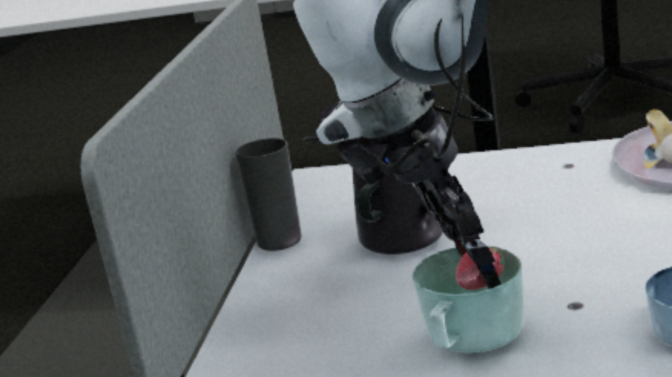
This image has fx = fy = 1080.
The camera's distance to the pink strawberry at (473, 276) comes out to 1.22m.
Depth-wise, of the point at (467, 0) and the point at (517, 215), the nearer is the point at (467, 0).
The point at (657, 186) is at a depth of 1.55m.
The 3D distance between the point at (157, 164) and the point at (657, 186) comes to 0.73m.
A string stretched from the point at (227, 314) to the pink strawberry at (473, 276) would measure 0.36m.
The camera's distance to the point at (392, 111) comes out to 1.11m.
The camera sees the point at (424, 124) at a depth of 1.13m.
